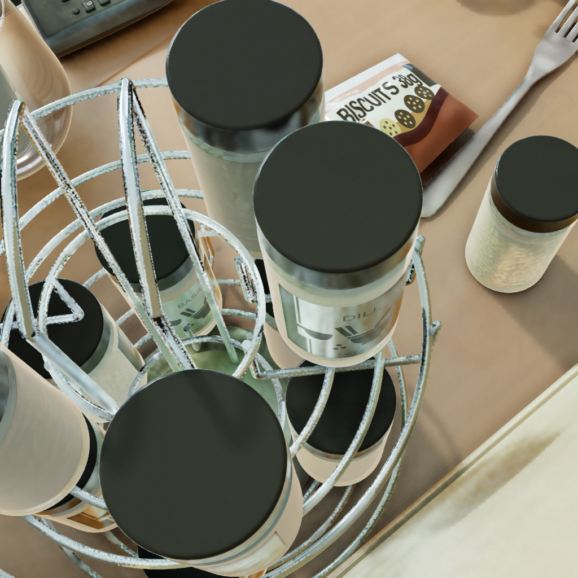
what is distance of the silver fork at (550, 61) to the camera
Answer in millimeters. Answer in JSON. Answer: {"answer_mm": 485}
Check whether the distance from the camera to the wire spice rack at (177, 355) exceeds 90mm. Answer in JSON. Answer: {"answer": true}
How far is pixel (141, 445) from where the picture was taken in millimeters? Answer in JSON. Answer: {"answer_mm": 188}
